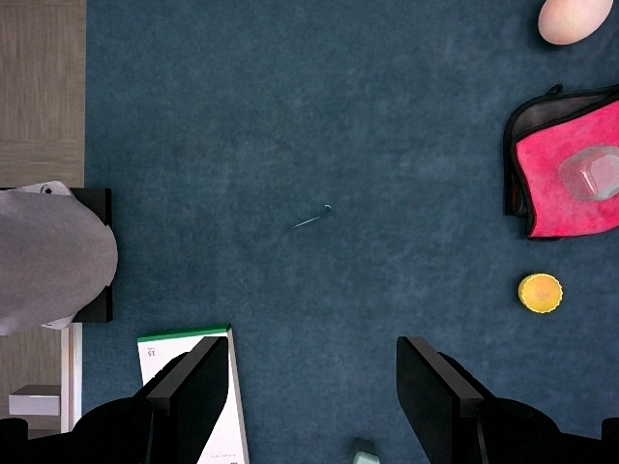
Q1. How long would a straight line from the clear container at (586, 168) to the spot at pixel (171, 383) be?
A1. About 41.9 centimetres.

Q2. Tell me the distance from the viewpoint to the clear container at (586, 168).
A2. That's 31.4 centimetres.

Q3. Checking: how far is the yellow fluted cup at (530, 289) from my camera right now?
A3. 37.3 centimetres.

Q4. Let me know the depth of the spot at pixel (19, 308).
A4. 28.8 centimetres or so.

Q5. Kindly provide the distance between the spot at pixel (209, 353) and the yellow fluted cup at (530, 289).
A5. I'd say 42.3 centimetres.

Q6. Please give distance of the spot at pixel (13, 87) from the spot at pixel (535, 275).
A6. Just about 170.6 centimetres.

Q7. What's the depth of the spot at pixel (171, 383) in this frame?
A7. Close to 6.7 centimetres.

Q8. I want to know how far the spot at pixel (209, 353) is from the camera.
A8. Depth: 8.2 centimetres.

